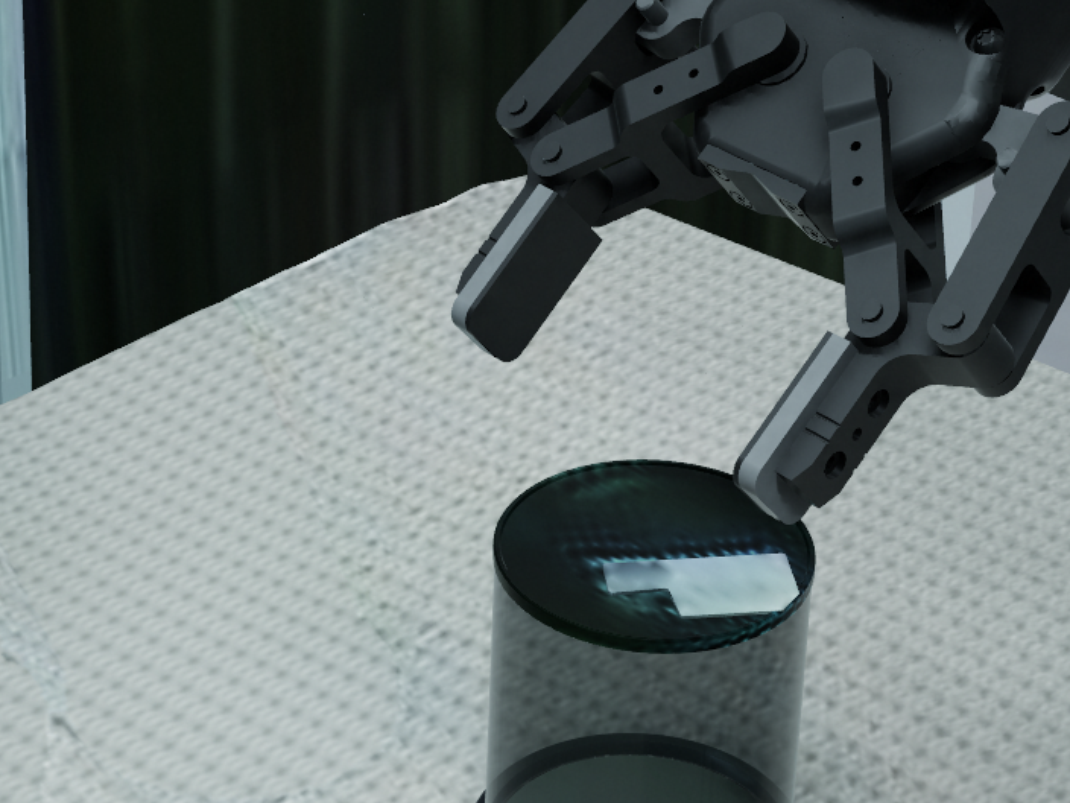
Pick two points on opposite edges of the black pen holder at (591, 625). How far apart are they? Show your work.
Real span ~ 7.9 cm
Edge pixels: (489, 700), (800, 709)
Span in the image = sqrt((800 - 489)**2 + (709 - 700)**2) = 311 px
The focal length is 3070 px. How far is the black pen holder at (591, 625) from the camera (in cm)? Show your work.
Distance = focal length * real span / span in the image = 3070 * 7.9 / 311 = 78.0 cm
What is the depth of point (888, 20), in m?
0.675
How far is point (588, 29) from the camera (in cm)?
71.8
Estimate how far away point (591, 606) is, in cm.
74.8
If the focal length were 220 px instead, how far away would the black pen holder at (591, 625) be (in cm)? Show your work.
Distance = focal length * real span / span in the image = 220 * 7.9 / 311 = 5.6 cm
